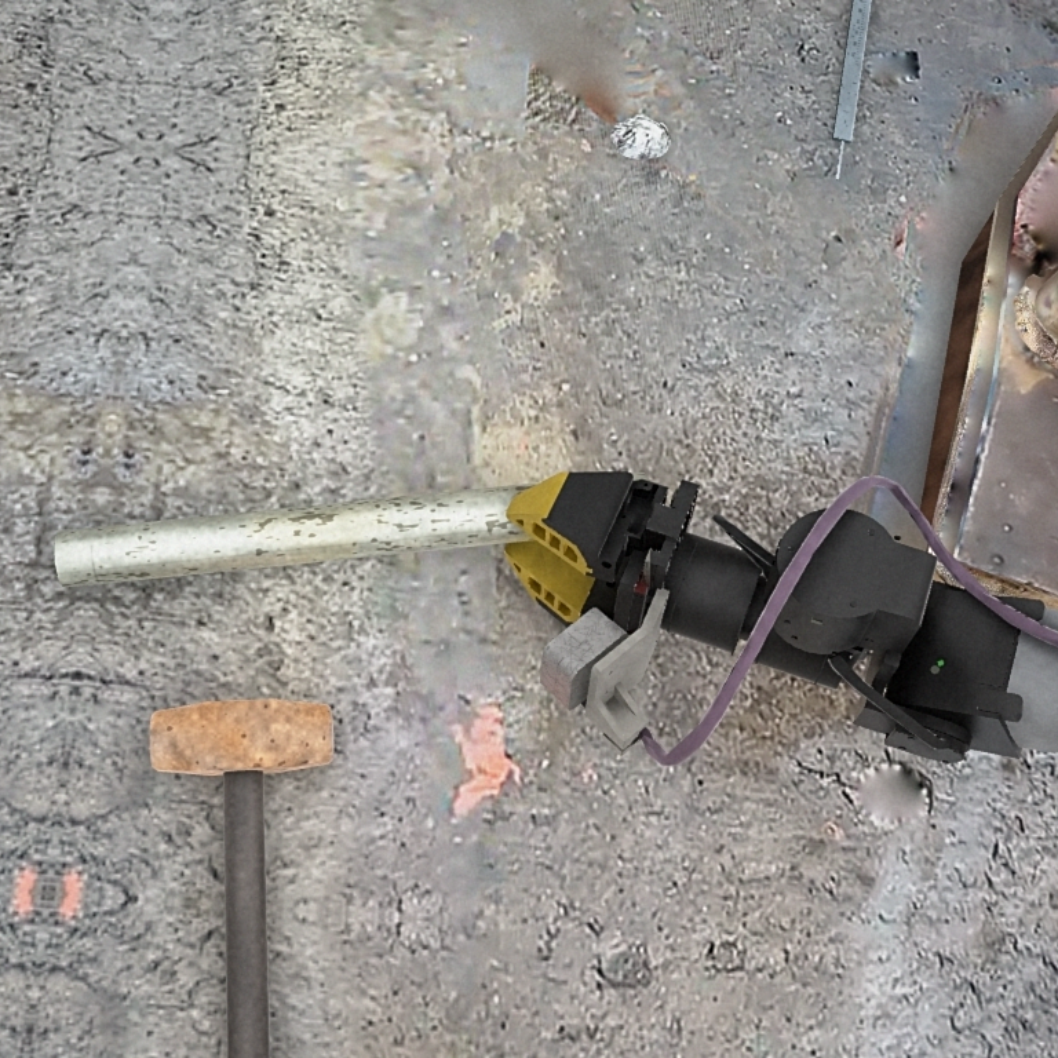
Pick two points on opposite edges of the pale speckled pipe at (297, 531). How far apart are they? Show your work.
Real size: about 3.3 cm
Endpoints: (295, 507), (301, 563)
Size in the image = sqrt((301 - 295)^2 + (563 - 507)^2) = 56 px
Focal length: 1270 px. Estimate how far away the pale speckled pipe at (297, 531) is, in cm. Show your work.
Distance from the camera = focal length * real size / size in the image = 1270 * 3.3 / 56 = 74.8 cm
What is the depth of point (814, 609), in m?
0.599
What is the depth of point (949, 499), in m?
0.748
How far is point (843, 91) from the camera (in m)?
0.898
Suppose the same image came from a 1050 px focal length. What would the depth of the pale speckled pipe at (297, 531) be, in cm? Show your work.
Distance from the camera = focal length * real size / size in the image = 1050 * 3.3 / 56 = 61.9 cm
